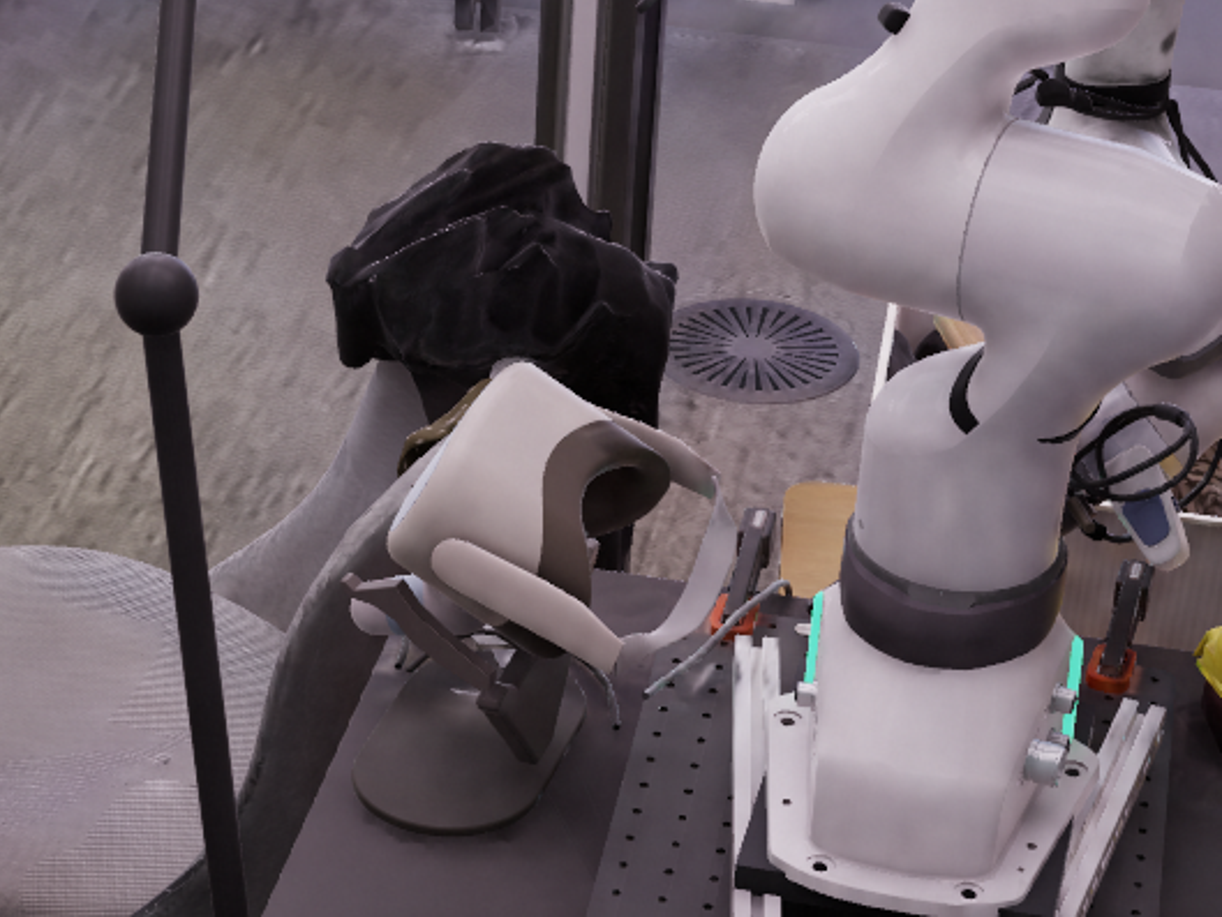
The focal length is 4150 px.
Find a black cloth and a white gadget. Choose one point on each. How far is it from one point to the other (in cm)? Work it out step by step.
Black cloth: pixel (470, 255), depth ≈ 278.6 cm
White gadget: pixel (504, 470), depth ≈ 222.7 cm
Difference across the image ≈ 13.1 cm
Depth difference = 278.6 - 222.7 = 55.9 cm
Straight-line distance = sqrt(difference across the image^2 + depth difference^2) = sqrt(13.1^2 + 55.9^2) = 57.4 cm
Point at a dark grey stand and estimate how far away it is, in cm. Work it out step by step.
Pixel: (472, 772)
Edge pixels: (390, 705), (584, 694)
Size in pixels = sqrt((584 - 390)^2 + (705 - 694)^2) = 194 px
True size ≈ 11.4 cm
Depth = focal length * true size / size in pixels = 4150 * 11.4 / 194 = 243.9 cm
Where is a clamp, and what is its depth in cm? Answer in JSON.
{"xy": [1119, 631], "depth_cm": 245.2}
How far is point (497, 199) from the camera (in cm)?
284.5
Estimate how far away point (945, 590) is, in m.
2.202
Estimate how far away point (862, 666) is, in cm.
221.9
